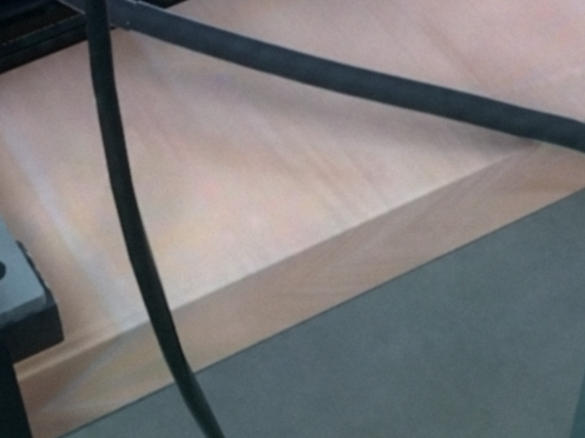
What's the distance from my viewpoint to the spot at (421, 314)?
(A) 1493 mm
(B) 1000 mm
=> (A)
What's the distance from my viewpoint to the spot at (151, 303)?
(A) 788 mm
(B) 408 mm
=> (B)
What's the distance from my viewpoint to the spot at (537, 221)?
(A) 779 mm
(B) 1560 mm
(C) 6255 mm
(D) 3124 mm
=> (B)
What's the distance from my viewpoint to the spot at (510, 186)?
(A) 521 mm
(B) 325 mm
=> (A)
